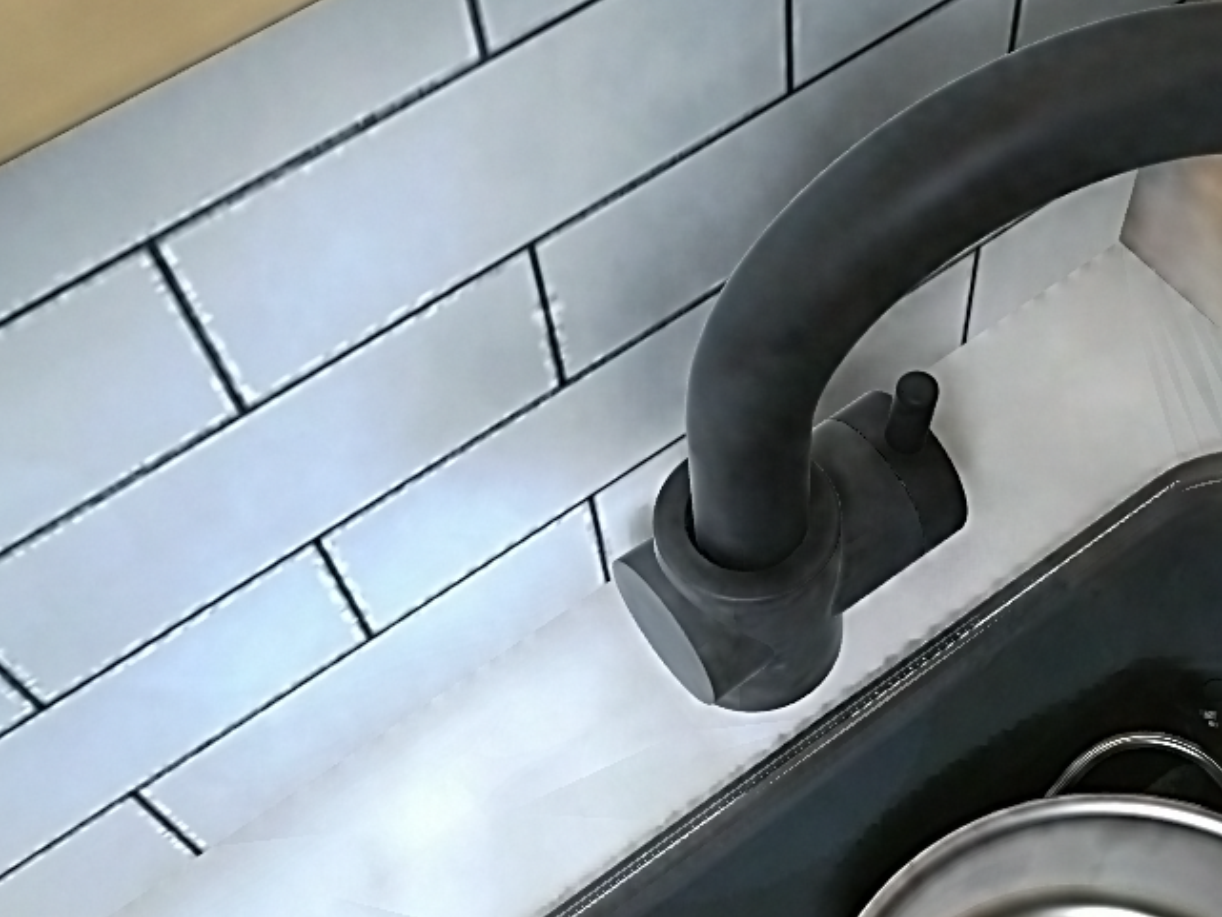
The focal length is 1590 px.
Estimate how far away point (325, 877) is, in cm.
30.7
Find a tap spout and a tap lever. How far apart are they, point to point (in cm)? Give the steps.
Tap spout: at (855, 241), depth: about 21.3 cm
Tap lever: at (885, 416), depth: about 30.0 cm
Gap in the image plane: about 2.0 cm
Depth gap = 30.0 - 21.3 = 8.7 cm
Total distance = sqrt(gap in the image plane^2 + depth gap^2) = sqrt(2.0^2 + 8.7^2) = 8.9 cm
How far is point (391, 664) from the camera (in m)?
0.303
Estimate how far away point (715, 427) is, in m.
0.242
